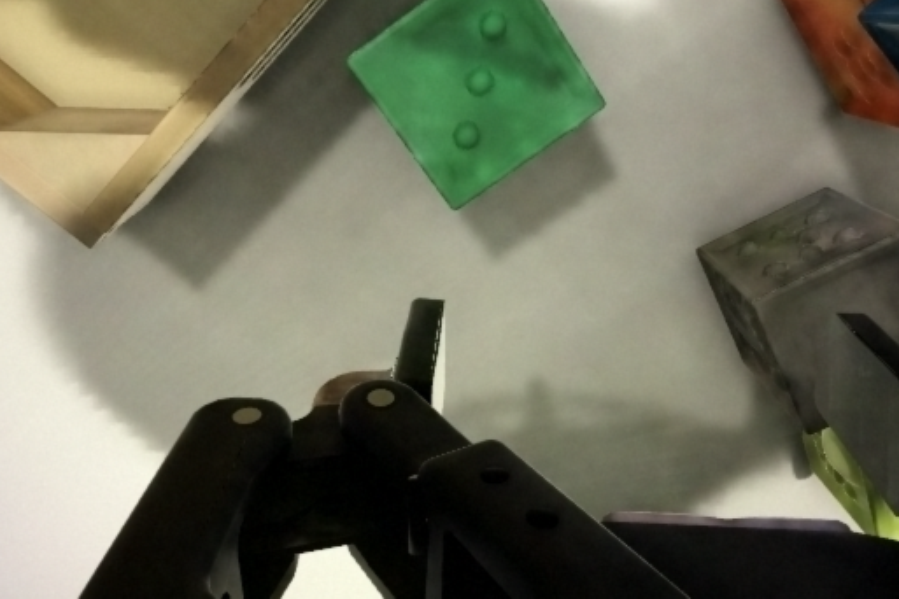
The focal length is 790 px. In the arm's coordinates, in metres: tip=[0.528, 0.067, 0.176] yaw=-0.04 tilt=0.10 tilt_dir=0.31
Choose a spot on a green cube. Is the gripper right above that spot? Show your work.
Green cube: pixel (465, 77)
Where the gripper would land: (537, 190)
Offset right in the picture ≈ -0.031 m
Offset up in the picture ≈ 0.046 m
Picture right, in the arm's axes = (cos(yaw), sin(yaw)) = (cos(-0.04), sin(-0.04)) = (0.999, -0.040)
Picture up, in the arm's axes = (-sin(yaw), cos(yaw)) = (0.040, 0.999)
Move = offset right × picture right + offset up × picture up = -0.031 × (0.999, -0.040) + 0.046 × (0.040, 0.999) = (-0.029, 0.047) m
Goal = tip + move = (0.528, 0.067) + (-0.029, 0.047) = (0.499, 0.114) m
Distance to move = √((-0.029)² + 0.047²) = 0.055 m
Lined up (within 0.02 m)? 0.055 ≥ 0.02, so no
